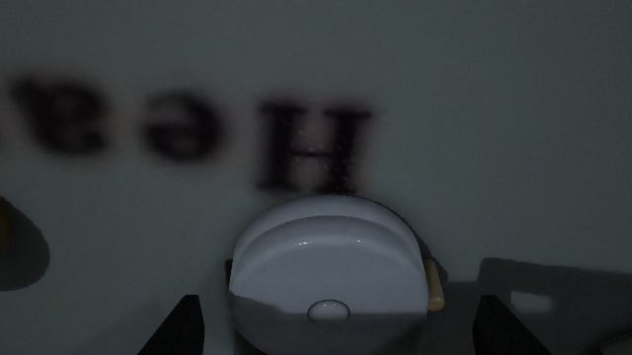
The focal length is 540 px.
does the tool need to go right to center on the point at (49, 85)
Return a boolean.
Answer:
False
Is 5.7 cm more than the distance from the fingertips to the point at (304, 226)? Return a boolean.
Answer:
True
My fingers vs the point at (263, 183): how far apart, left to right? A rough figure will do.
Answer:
Left 2 cm
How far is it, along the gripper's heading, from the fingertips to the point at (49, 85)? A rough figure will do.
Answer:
2 cm
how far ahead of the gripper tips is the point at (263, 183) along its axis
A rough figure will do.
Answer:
2 cm
